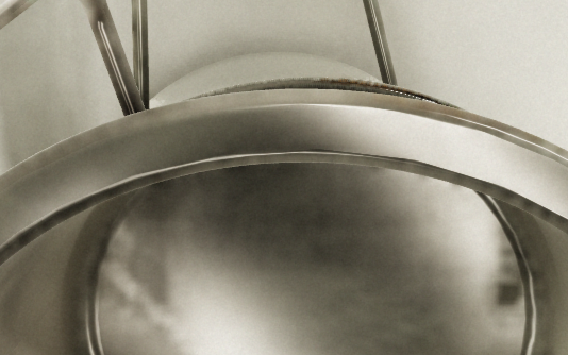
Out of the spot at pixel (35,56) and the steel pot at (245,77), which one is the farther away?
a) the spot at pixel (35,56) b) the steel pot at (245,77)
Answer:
a)
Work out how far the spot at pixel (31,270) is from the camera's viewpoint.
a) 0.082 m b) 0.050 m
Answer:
a)
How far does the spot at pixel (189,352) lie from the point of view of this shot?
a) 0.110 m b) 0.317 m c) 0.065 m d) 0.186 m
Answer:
a)
